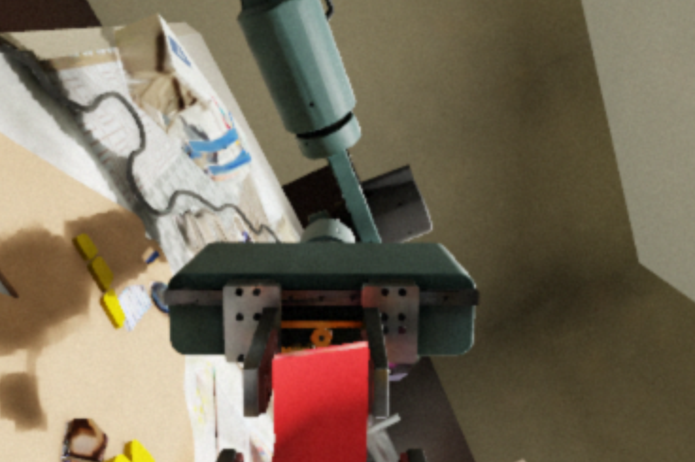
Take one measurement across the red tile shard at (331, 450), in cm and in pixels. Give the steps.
Real size ≈ 3.2 cm
Opposite edges: (274, 445), (366, 453)
Size in the image = sqrt((366 - 274)^2 + (453 - 445)^2) = 92 px
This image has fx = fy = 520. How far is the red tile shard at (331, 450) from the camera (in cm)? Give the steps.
Distance from the camera = focal length * real size / size in the image = 520 * 3.2 / 92 = 18.1 cm
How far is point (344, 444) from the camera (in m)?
0.180
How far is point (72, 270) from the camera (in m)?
0.344
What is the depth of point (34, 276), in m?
0.306
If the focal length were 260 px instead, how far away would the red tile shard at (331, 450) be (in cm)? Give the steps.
Distance from the camera = focal length * real size / size in the image = 260 * 3.2 / 92 = 9.0 cm
